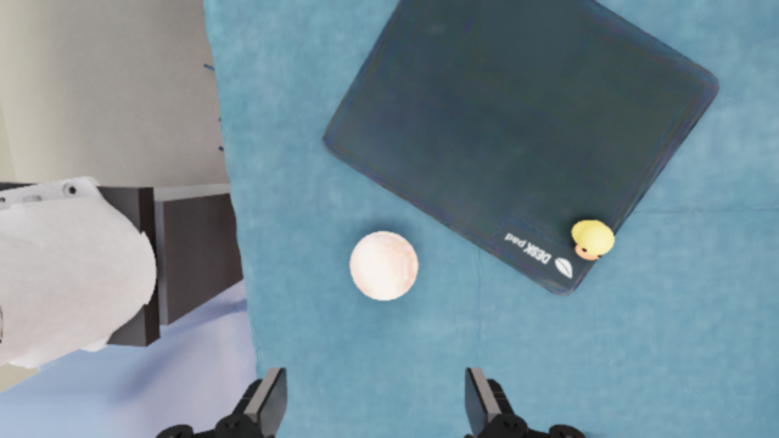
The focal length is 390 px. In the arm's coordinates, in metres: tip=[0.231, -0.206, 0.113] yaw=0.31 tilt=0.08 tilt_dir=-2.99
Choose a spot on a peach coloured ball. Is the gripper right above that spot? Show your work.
Peach coloured ball: at (374, 263)
Where the gripper would land: (396, 283)
Offset right in the image ≈ -0.020 m
Offset up in the image ≈ 0.019 m
Image right, in the arm's axes = (cos(yaw), sin(yaw)) = (cos(0.31), sin(0.31)) = (0.952, 0.305)
Image up, in the arm's axes = (-sin(yaw), cos(yaw)) = (-0.305, 0.952)
Move = offset right × image right + offset up × image up = -0.020 × (0.952, 0.305) + 0.019 × (-0.305, 0.952) = (-0.025, 0.012) m
New position = tip + move = (0.231, -0.206) + (-0.025, 0.012) = (0.206, -0.194) m
Length of the move = √((-0.025)² + 0.012²) = 0.028 m
Lined up (within 0.02 m)? 0.028 ≥ 0.02, so no
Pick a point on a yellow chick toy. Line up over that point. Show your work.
Yellow chick toy: at (597, 234)
Where the gripper would land: (396, 283)
Offset right in the image ≈ 0.179 m
Offset up in the image ≈ 0.044 m
Image right, in the arm's axes = (cos(yaw), sin(yaw)) = (cos(0.31), sin(0.31)) = (0.952, 0.305)
Image up, in the arm's axes = (-sin(yaw), cos(yaw)) = (-0.305, 0.952)
Move = offset right × image right + offset up × image up = 0.179 × (0.952, 0.305) + 0.044 × (-0.305, 0.952) = (0.157, 0.096) m
New position = tip + move = (0.231, -0.206) + (0.157, 0.096) = (0.388, -0.110) m
Length of the move = √(0.157² + 0.096²) = 0.184 m
Lined up before moving (within 0.02 m)? 0.184 ≥ 0.02, so no
